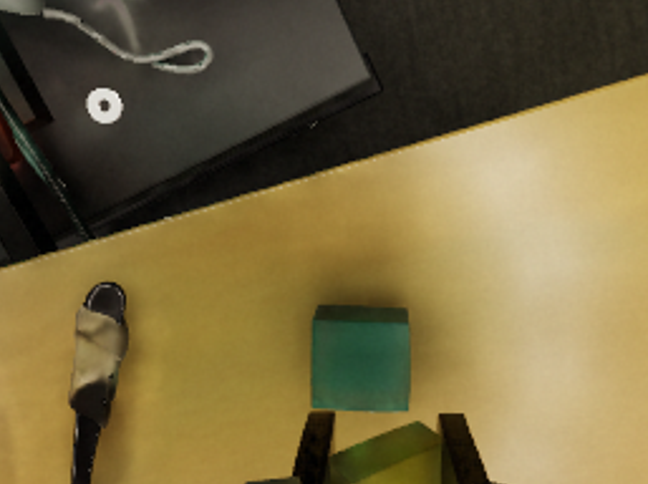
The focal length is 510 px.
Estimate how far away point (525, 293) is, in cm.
19.9
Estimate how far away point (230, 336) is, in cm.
20.5
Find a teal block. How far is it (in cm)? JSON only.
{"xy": [369, 339], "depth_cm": 17.7}
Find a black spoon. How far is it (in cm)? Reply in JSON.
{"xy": [99, 331], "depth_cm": 19.8}
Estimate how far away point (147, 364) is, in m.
0.21
